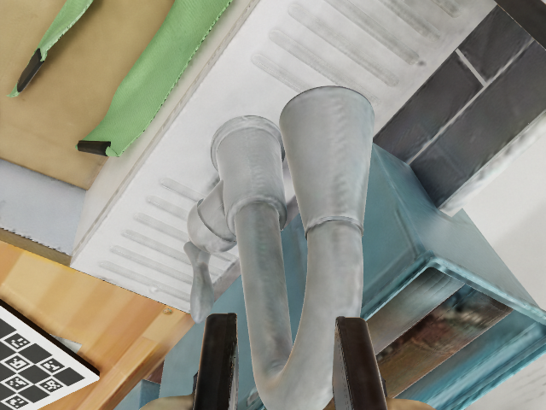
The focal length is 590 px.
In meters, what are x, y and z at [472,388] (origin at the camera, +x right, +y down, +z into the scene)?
(0.104, 0.096, 0.308)

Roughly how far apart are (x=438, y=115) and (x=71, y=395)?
41.7 centimetres

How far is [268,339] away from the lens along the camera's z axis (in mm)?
259

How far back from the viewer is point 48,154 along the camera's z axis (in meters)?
0.486

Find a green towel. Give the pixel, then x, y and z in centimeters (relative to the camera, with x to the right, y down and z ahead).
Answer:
(168, 56), at (-7.5, -10.6, 42.0)

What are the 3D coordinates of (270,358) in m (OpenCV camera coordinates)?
(-0.001, 0.065, 0.248)

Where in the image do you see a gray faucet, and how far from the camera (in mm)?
[281, 368], 235 mm

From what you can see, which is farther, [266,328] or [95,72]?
[95,72]

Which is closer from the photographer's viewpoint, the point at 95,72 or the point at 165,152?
the point at 165,152

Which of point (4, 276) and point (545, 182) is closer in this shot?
point (4, 276)

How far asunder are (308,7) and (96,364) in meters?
0.361

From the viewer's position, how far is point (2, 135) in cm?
46.7

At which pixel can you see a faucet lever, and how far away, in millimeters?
(205, 301), 338 millimeters

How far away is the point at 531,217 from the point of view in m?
1.293

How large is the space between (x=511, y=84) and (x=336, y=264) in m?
0.179

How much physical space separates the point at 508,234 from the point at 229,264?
3.352 feet

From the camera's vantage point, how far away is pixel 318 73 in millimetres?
368

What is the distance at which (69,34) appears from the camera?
1.398 ft

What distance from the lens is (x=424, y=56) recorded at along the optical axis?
14.52 inches

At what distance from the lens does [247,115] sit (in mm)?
380
